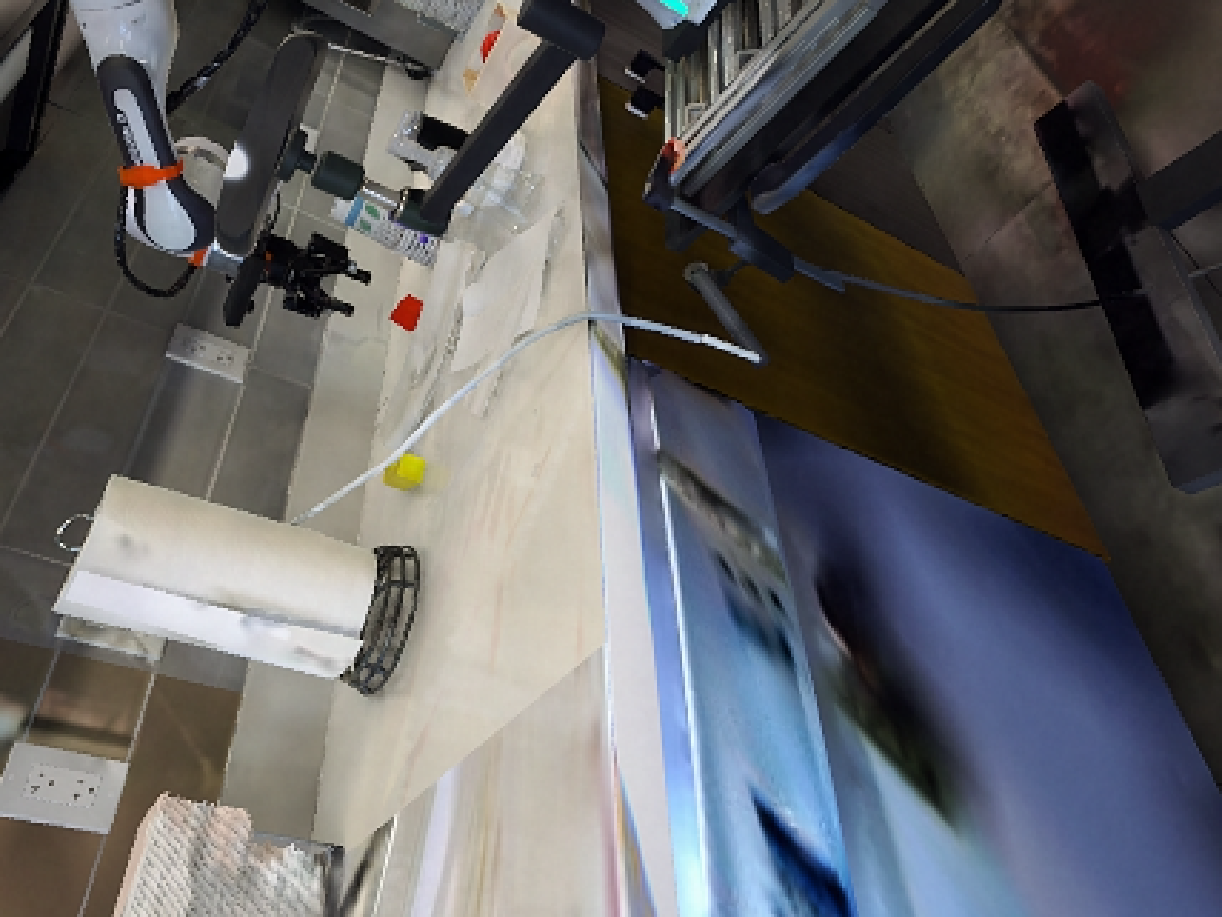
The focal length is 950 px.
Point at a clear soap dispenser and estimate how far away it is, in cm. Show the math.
Position in the image: (495, 189)
Edge pixels: (491, 216), (522, 171)
Apparent size = √((522 − 491)² + (216 − 171)²) = 55 px
Actual size ≈ 6.5 cm
Distance from the camera = focal length × actual size ÷ apparent size = 950 × 6.5 ÷ 55 = 112.3 cm
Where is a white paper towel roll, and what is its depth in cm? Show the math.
Position in the image: (292, 604)
Edge pixels: (82, 543), (368, 612)
Apparent size = √((368 − 82)² + (612 − 543)²) = 294 px
Actual size ≈ 28.0 cm
Distance from the camera = focal length × actual size ÷ apparent size = 950 × 28.0 ÷ 294 = 90.5 cm
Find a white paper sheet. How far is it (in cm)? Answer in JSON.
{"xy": [475, 344], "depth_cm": 114.8}
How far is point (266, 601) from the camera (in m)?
0.936
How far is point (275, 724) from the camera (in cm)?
110.2
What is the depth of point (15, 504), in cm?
111.8
